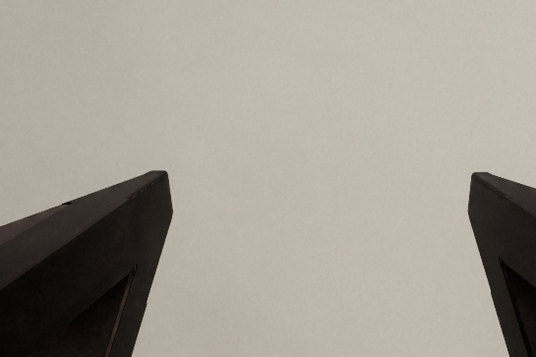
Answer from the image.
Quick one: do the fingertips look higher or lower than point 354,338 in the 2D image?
Higher.
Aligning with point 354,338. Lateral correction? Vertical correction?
Right: 12 mm / down: 130 mm.
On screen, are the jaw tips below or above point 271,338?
Above.
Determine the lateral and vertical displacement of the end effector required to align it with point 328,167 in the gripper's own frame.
Right: 4 mm / down: 68 mm.
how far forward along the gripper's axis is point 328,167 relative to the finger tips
118 mm.
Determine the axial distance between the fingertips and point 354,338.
87 mm.
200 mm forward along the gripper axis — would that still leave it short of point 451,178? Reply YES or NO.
NO.
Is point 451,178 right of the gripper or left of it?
Right.
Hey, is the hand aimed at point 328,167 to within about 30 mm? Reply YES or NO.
NO.
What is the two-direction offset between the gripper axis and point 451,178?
Right: 53 mm / down: 75 mm.
